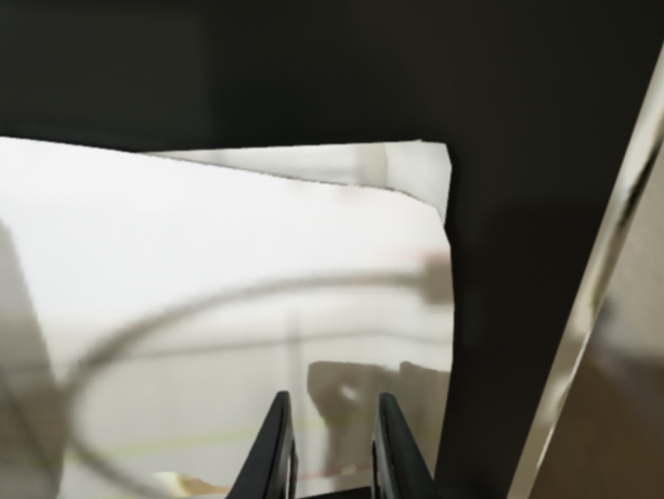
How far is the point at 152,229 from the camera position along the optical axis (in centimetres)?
10.4

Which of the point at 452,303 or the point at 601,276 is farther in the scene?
the point at 601,276

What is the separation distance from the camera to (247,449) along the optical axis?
0.484 feet

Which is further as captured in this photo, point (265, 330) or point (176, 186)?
point (265, 330)

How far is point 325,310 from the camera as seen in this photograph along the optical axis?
0.125 metres

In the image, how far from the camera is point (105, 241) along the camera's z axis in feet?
0.338

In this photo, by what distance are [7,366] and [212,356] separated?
2.18 inches

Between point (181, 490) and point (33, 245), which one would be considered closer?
point (33, 245)

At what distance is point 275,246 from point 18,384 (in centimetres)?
8.5

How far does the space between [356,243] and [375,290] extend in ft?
0.058

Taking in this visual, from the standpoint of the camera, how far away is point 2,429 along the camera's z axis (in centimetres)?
12.5

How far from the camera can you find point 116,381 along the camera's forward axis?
0.123 meters

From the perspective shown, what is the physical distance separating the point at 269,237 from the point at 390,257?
0.036m

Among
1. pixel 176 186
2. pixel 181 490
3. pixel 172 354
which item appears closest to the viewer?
pixel 176 186

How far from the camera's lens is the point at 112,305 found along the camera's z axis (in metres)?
0.112

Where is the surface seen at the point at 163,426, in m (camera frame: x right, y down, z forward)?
(-0.056, 0.059, 0.136)

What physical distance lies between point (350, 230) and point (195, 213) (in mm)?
41

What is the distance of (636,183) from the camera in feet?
0.497

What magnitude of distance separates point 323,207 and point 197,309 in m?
0.047

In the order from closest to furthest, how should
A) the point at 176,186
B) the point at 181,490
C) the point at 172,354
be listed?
the point at 176,186
the point at 172,354
the point at 181,490

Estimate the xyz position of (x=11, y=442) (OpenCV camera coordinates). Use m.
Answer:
(-0.100, 0.060, 0.128)

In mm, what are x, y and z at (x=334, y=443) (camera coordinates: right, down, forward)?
(1, 73, 154)

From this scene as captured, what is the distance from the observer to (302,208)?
0.355ft
